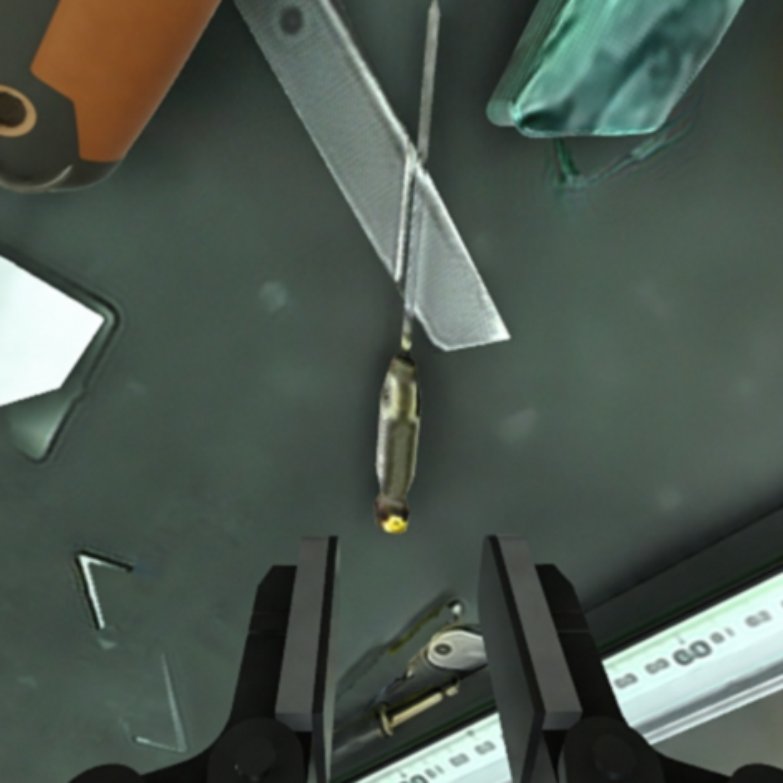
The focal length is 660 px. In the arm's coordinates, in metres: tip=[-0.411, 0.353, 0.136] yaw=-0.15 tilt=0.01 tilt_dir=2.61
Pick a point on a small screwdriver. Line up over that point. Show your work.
Small screwdriver: pixel (395, 402)
Spot straight below the gripper: (401, 451)
Gap right in the picture ≈ -0.001 m
Gap up in the picture ≈ 0.014 m
Picture right, in the arm's axes = (cos(yaw), sin(yaw)) = (cos(-0.15), sin(-0.15)) = (0.989, -0.149)
Picture up, in the arm's axes = (-sin(yaw), cos(yaw)) = (0.149, 0.989)
Move = gap right × picture right + gap up × picture up = -0.001 × (0.989, -0.149) + 0.014 × (0.149, 0.989) = (0.001, 0.014) m
Goal = tip + move = (-0.411, 0.353) + (0.001, 0.014) = (-0.410, 0.367) m
Length of the move = √(0.001² + 0.014²) = 0.014 m
Lined up before moving (within 0.02 m)? 0.014 < 0.02, so yes
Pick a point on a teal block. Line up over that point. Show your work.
Teal block: pixel (626, 2)
Spot straight below the gripper: (401, 451)
Gap right in the picture ≈ 0.030 m
Gap up in the picture ≈ 0.097 m
Picture right, in the arm's axes = (cos(yaw), sin(yaw)) = (cos(-0.15), sin(-0.15)) = (0.989, -0.149)
Picture up, in the arm's axes = (-sin(yaw), cos(yaw)) = (0.149, 0.989)
Move = gap right × picture right + gap up × picture up = 0.030 × (0.989, -0.149) + 0.097 × (0.149, 0.989) = (0.044, 0.091) m
Goal = tip + move = (-0.411, 0.353) + (0.044, 0.091) = (-0.367, 0.444) m
Length of the move = √(0.044² + 0.091²) = 0.101 m
Lined up before moving (within 0.02 m)? 0.101 ≥ 0.02, so no
